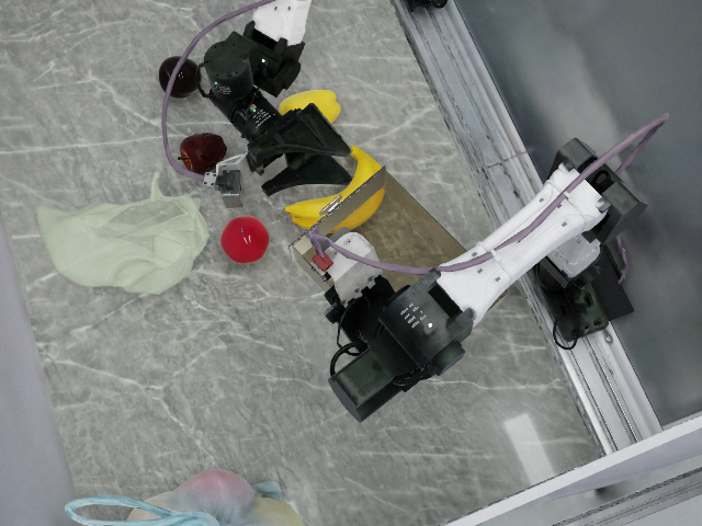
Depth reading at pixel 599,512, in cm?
About 125 cm.
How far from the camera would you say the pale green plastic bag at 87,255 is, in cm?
About 119 cm.
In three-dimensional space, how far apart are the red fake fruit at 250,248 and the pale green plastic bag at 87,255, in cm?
About 23 cm.
